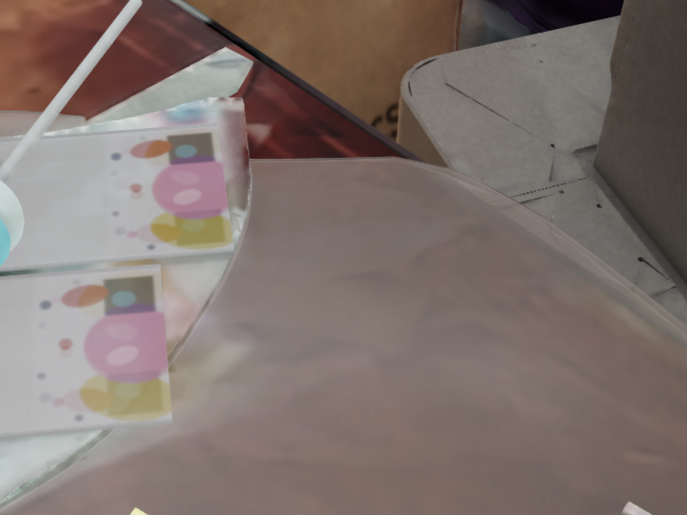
Q1. How far does the spot at pixel (129, 37) lie from the point of view of this shot? Roughly is fine.
A1. 38 cm

Q2. Quick one: depth of the spot at pixel (581, 237)? Roughly is fine.
A2. 84 cm

Q3. Report the depth value at the spot at pixel (188, 28). Roughly is fine.
A3. 39 cm

Q4. Is the spot at pixel (433, 115) more distant from the camera than 220 cm? Yes or no?
A4. No

Q5. Of the spot at pixel (578, 59) and the spot at pixel (648, 190), is the latter farther from the camera? Yes or no?
A5. No

Q6. Quick one: depth of the spot at pixel (2, 253)? Roughly is fine.
A6. 28 cm

